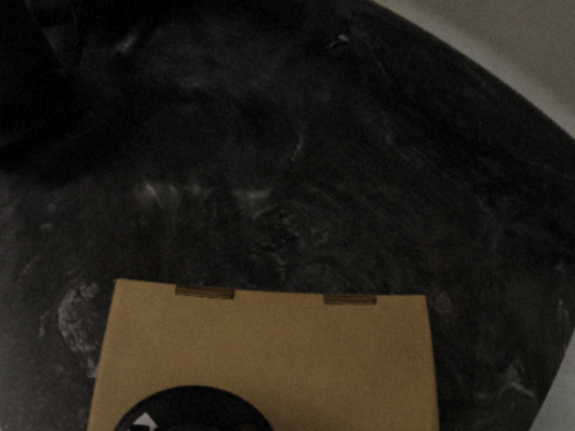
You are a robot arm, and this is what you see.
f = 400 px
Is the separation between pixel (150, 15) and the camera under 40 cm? No
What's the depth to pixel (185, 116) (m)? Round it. 0.44 m
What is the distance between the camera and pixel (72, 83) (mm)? 404 mm
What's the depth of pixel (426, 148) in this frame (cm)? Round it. 48 cm
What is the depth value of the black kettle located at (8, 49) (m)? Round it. 0.30 m
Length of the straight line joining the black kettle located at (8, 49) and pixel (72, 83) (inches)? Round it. 4 in
